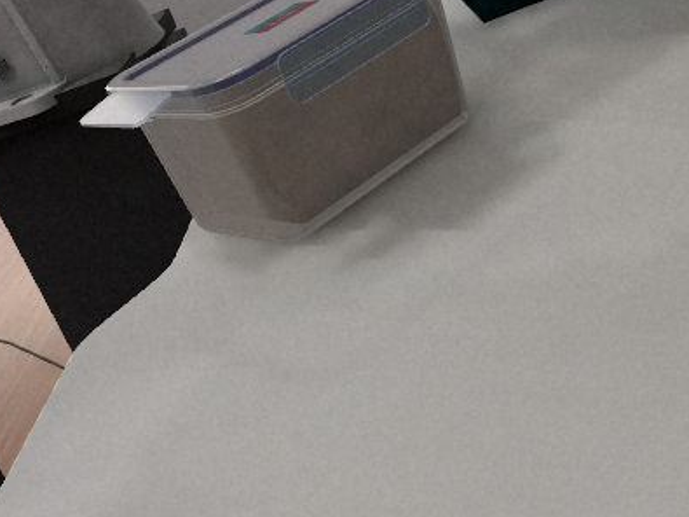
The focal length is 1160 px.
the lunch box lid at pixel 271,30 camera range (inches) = 17.1
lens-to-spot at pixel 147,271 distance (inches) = 32.7
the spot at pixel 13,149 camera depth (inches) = 31.3
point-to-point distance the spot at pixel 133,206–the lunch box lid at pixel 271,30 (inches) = 15.7
